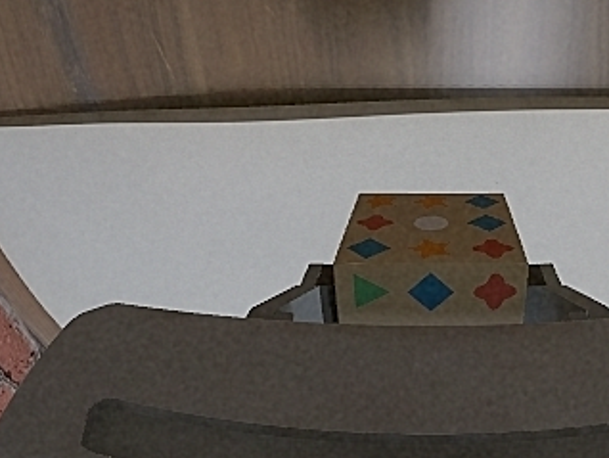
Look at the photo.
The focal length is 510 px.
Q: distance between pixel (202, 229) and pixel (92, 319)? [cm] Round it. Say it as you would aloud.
Twenty-two centimetres
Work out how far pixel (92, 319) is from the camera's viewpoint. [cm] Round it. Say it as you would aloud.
Fourteen centimetres
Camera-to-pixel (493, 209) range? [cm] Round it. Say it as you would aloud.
Sixteen centimetres
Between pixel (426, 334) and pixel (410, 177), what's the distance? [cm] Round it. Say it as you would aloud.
Eighteen centimetres
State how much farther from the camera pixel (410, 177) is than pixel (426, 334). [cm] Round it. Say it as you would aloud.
Seventeen centimetres
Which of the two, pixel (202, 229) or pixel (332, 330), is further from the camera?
Pixel (202, 229)
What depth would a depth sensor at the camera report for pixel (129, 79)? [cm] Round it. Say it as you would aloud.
Twenty-nine centimetres
